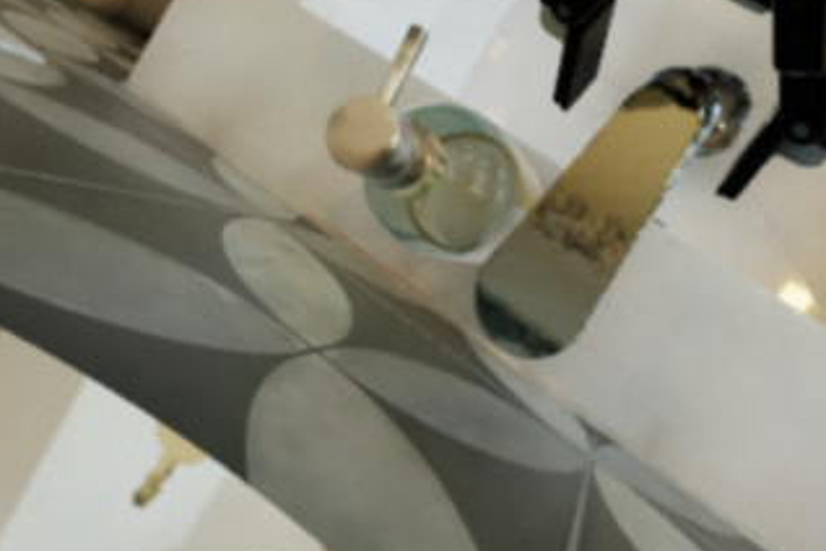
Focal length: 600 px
What size is the chrome tap handle along its longest edge in mm? Write numbers in words.
One hundred sixteen millimetres

Seen from the camera, which is farther off, the chrome tap handle or the clear glass soap dispenser?
The clear glass soap dispenser

how wide the chrome tap handle is in mm? Write numbers in words.
Thirty-eight millimetres

